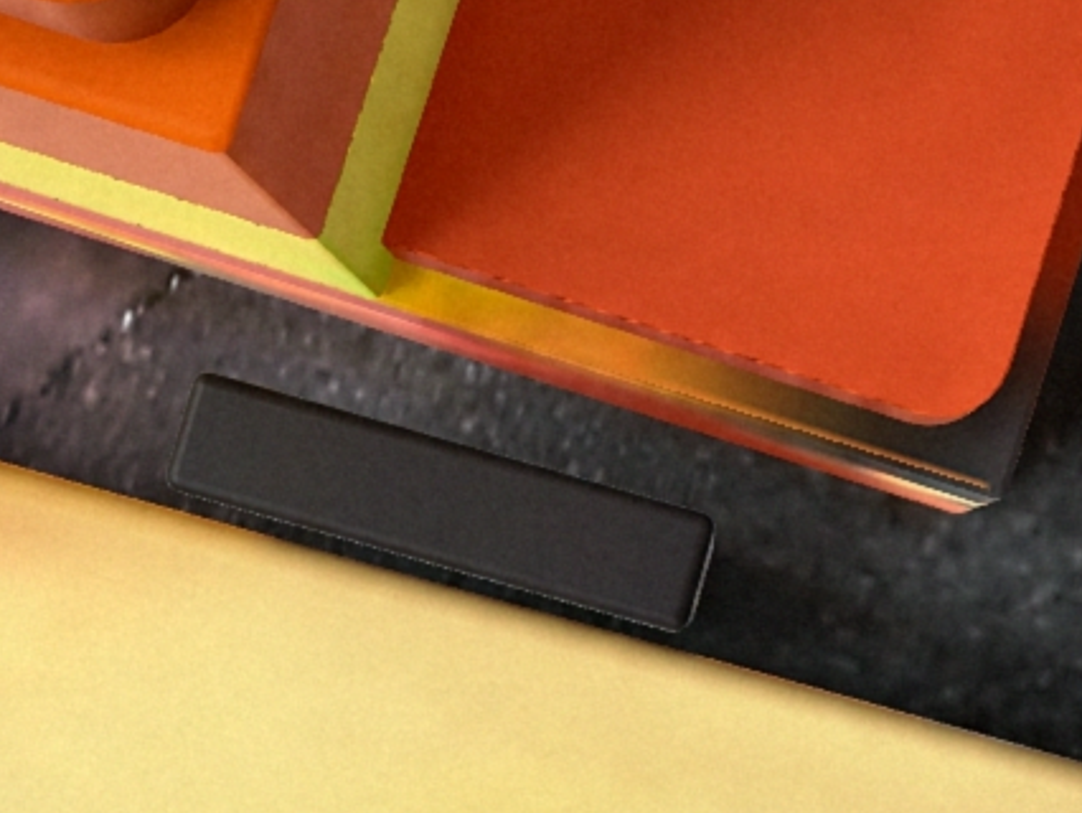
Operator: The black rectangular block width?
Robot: 15 millimetres
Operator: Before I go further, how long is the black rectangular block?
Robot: 65 millimetres
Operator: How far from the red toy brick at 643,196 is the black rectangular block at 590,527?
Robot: 62 millimetres
